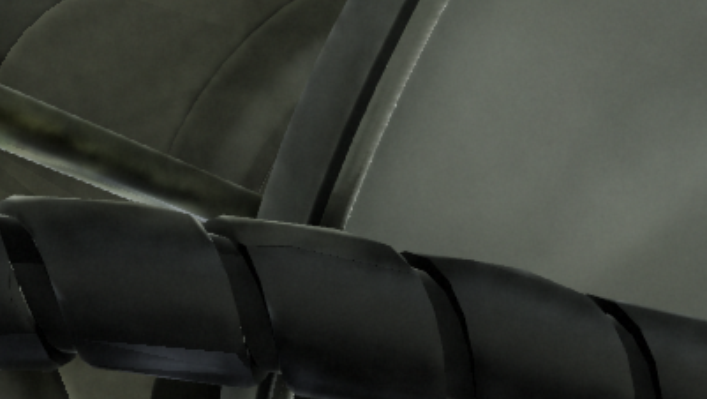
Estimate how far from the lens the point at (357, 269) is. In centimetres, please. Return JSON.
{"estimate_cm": 7.8}
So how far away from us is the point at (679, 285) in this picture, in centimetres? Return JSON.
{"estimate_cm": 18.2}
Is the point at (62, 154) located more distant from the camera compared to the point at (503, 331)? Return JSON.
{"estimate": true}
